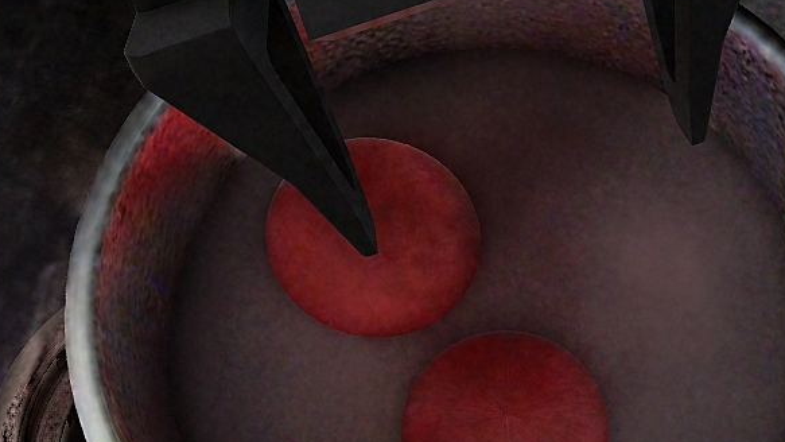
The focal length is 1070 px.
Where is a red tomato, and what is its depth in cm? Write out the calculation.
Position in the image: (525, 430)
Opposite edges: (401, 432), (608, 432)
Span in the image = 608 - 401 = 207 px
Real span ~ 5.8 cm
Distance from the camera = focal length * real span / span in the image = 1070 * 5.8 / 207 = 30.0 cm
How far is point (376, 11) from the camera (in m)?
0.114
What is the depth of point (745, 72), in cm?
33.2
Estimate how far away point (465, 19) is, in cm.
36.7
